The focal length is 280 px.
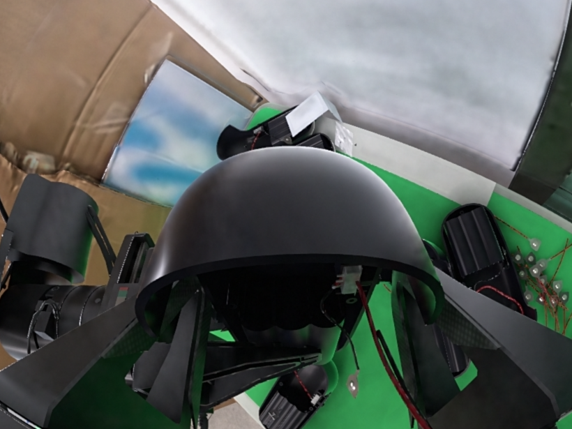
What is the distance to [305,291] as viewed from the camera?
11.3cm

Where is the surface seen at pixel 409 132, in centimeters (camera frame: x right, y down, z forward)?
(16.2, -10.9, 33.7)

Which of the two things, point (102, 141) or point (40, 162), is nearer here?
point (40, 162)

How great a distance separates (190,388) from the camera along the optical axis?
75mm

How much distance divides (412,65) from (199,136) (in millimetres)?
299

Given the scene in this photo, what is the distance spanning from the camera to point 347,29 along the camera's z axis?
0.671 feet

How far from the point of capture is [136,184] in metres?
0.346

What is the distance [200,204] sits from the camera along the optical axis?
43mm

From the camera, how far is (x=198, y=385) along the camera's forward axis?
0.263 feet

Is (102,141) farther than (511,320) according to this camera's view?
Yes

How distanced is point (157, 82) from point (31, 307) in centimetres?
28.9

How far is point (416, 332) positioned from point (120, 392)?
3.42 inches

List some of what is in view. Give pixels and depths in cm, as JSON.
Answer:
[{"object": "white paper label", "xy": [319, 106], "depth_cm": 32.2}, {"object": "black battery holder", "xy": [296, 389], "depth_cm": 28.6}, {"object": "black curved shell", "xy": [275, 222], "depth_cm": 3.6}]

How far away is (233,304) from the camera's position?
10.0 cm

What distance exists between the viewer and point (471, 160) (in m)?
0.294

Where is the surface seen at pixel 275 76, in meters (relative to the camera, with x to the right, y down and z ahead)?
(-0.019, -0.214, 0.402)

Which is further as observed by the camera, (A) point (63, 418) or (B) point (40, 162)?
(B) point (40, 162)

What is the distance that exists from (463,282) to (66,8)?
49.2cm
